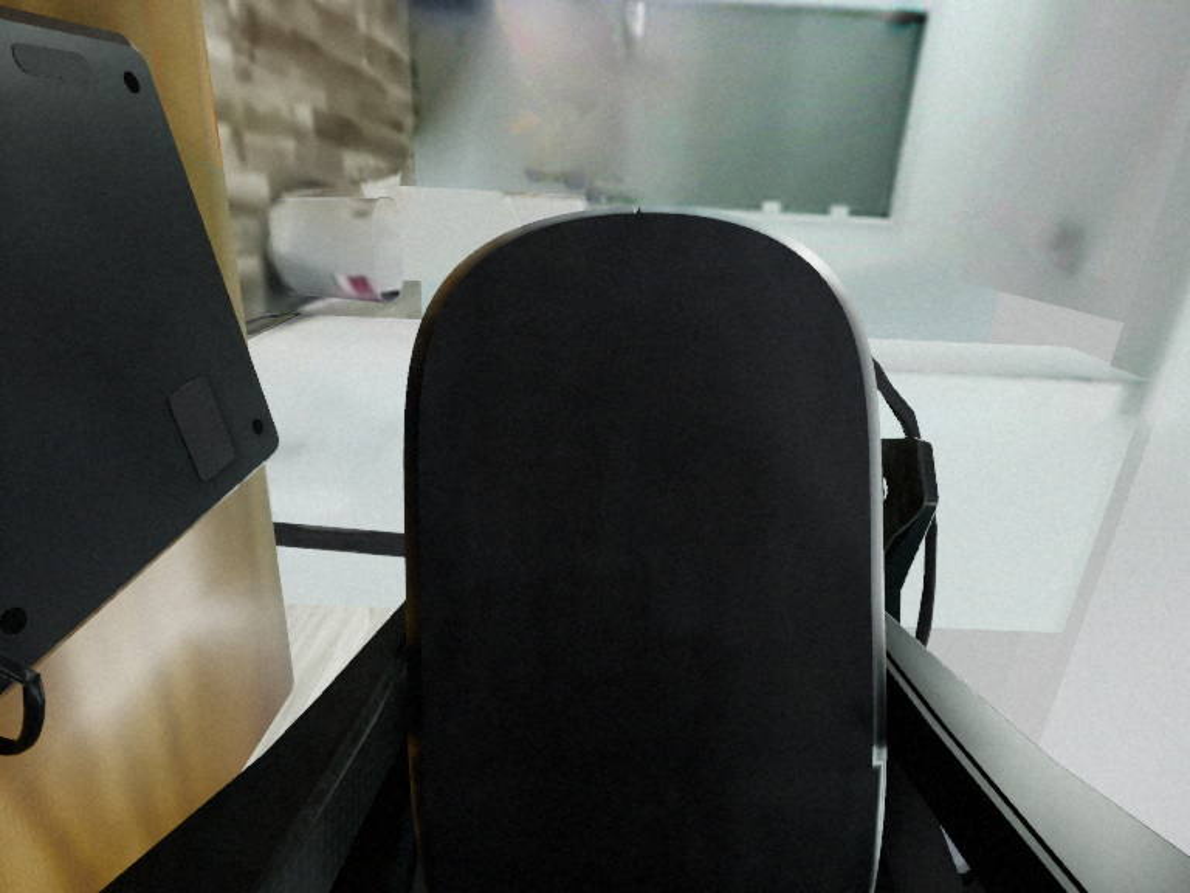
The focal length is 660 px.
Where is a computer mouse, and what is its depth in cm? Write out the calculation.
Pixel: (701, 614)
Edge pixels: (404, 549), (882, 549)
Size in pixels = 882 - 404 = 478 px
Actual size ≈ 5.5 cm
Depth = focal length * actual size / size in pixels = 660 * 5.5 / 478 = 7.6 cm
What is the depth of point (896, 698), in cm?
7.6
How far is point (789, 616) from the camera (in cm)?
7.5
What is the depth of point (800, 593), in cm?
7.5
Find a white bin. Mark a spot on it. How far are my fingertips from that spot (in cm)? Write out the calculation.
Where the fingertips would meet: at (631, 627), depth ≈ 9.9 cm
White bin: at (313, 264), depth ≈ 184.1 cm
Ahead = object depth - fingertip depth = 184.1 - 9.9 = 174.2 cm
Right of the fingertips ≈ -78.7 cm
Down from the fingertips ≈ -53.3 cm
Total distance = sqrt(ahead^2 + right^2 + down^2) = sqrt(174.2^2 + (-78.7)^2 + (-53.3)^2) = 198.4 cm
